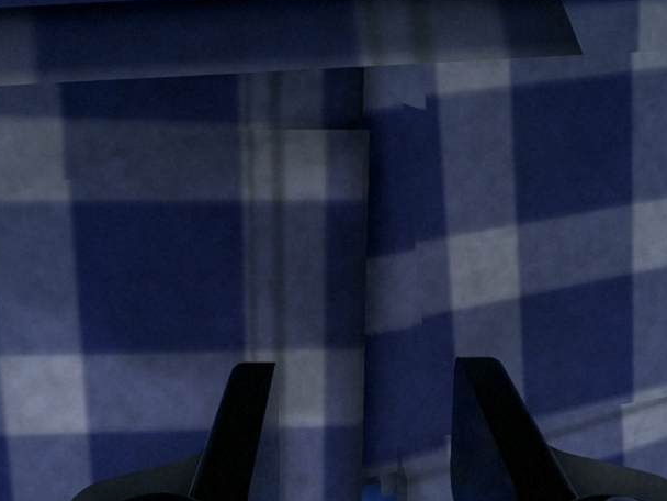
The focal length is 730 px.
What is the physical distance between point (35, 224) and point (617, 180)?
106 millimetres

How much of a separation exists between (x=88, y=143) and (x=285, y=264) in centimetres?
3.6

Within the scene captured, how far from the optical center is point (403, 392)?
0.452 ft

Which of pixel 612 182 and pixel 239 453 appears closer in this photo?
pixel 239 453

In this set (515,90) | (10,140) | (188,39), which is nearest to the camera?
(188,39)

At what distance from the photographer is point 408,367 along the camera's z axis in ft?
0.449

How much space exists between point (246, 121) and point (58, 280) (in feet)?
0.130

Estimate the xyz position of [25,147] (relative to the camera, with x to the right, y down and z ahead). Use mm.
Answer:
(-47, -16, 113)

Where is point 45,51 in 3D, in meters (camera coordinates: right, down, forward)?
(-0.024, -0.016, 0.060)

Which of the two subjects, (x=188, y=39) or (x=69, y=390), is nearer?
(x=188, y=39)

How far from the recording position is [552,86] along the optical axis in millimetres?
135

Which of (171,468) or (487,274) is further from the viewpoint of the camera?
(487,274)

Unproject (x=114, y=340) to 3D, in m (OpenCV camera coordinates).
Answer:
(-0.036, 0.015, 0.122)

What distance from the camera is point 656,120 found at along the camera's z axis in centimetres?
14.3

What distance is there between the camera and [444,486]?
0.143 meters

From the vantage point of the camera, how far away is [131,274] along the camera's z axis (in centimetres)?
11.9

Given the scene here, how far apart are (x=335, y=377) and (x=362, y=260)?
21mm

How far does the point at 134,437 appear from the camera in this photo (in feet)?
0.413

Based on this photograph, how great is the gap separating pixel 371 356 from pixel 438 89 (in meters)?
0.049

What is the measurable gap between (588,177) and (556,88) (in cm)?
1.9

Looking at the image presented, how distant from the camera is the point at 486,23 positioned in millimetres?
66

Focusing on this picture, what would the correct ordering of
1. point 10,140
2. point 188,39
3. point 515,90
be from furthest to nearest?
1. point 515,90
2. point 10,140
3. point 188,39

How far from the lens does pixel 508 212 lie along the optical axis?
137 mm
